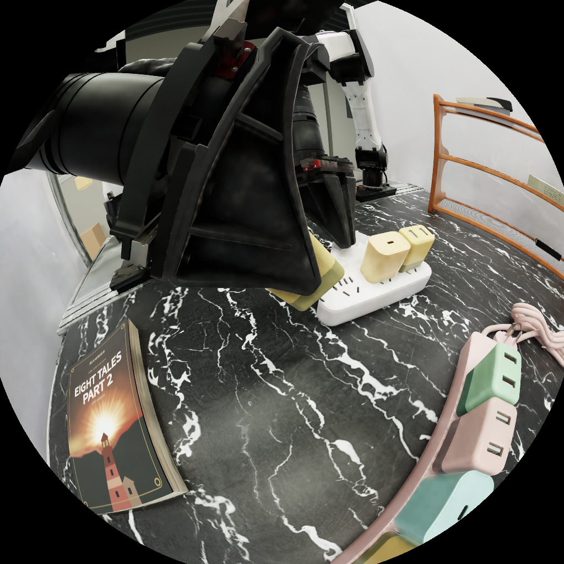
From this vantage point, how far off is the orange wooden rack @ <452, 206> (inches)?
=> 15.9 inches.
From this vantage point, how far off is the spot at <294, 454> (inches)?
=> 4.4 inches.
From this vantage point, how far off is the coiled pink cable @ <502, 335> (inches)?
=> 4.8 inches.
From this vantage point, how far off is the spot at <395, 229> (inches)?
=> 13.9 inches.
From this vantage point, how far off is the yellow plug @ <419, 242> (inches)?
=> 6.6 inches.
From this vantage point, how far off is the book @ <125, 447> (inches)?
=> 3.7 inches.
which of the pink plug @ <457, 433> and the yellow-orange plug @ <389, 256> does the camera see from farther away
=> The yellow-orange plug.
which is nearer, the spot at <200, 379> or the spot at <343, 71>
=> The spot at <200, 379>.
